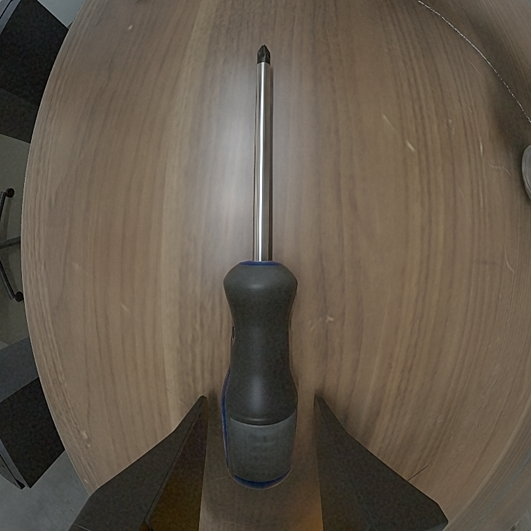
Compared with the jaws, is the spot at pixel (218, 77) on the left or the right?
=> I'd say left.
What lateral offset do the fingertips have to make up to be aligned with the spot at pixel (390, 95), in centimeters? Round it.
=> It's 7 cm right.
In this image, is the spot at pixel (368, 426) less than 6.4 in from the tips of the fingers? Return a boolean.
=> true
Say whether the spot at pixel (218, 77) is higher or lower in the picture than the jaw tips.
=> The spot at pixel (218, 77) is higher in the picture.
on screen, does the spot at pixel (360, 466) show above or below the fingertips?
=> In the camera image, the spot at pixel (360, 466) is below the fingertips.
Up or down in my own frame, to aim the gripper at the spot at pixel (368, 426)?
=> Move down.
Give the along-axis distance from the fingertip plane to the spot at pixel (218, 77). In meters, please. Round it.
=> The spot at pixel (218, 77): 0.01 m.
